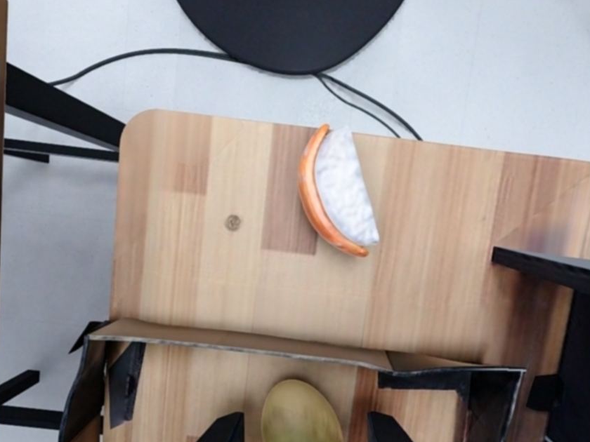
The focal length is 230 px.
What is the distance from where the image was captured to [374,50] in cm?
64.0

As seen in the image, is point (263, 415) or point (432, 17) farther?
point (432, 17)

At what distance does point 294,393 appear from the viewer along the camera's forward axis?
10.1 centimetres

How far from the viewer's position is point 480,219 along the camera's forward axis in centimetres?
11.6

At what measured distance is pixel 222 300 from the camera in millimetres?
124

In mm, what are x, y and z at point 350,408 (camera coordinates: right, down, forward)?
(31, 104, 120)

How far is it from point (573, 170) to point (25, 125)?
3.480ft

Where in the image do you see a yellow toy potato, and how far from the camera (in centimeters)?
[297, 428], 9.1 centimeters

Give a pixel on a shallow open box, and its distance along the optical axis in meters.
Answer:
[491, 396], 0.103 meters

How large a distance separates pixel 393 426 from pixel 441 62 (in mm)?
819

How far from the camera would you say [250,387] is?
0.123 meters

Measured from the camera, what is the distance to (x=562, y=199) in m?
0.114

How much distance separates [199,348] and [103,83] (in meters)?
0.835

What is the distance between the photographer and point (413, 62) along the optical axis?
0.634 metres

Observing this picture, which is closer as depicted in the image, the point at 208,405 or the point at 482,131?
the point at 208,405

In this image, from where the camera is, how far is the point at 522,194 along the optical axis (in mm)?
115

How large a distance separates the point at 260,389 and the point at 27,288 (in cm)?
93.0

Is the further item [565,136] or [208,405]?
[565,136]

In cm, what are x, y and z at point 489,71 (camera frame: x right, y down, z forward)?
(52.3, -39.4, 62.3)
